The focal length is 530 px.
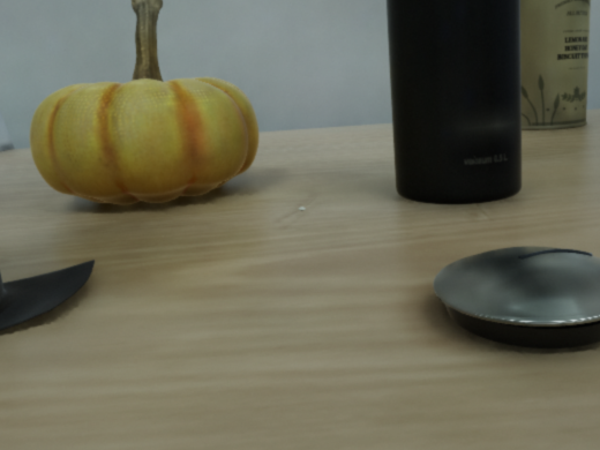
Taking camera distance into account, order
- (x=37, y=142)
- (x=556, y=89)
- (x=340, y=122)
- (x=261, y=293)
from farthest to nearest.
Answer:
1. (x=340, y=122)
2. (x=556, y=89)
3. (x=37, y=142)
4. (x=261, y=293)

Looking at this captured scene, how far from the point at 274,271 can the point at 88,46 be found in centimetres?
75.5

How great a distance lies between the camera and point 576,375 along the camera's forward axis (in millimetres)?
103

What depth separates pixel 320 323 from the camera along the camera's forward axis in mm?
139

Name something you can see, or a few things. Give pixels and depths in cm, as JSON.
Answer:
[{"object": "yellow pumpkin", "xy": [139, 139], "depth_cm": 27.2}, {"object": "small round silver lid", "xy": [519, 302], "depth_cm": 11.3}]

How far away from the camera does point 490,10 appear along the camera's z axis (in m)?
0.223

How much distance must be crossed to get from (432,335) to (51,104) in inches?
9.76

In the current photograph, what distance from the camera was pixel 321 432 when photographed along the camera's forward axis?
3.80 inches

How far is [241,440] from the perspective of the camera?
0.097 metres

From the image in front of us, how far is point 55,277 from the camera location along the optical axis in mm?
189

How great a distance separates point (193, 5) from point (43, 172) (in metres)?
0.573

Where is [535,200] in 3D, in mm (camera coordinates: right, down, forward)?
(112, -12, 242)

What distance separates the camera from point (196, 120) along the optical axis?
28.4 cm

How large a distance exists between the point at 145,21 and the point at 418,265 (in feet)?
0.771

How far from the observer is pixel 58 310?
0.546 ft

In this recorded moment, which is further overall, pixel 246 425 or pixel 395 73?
pixel 395 73

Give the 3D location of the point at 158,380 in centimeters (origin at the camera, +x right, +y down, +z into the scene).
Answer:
(-3.0, 3.4, 12.1)

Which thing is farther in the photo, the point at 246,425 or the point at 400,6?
the point at 400,6
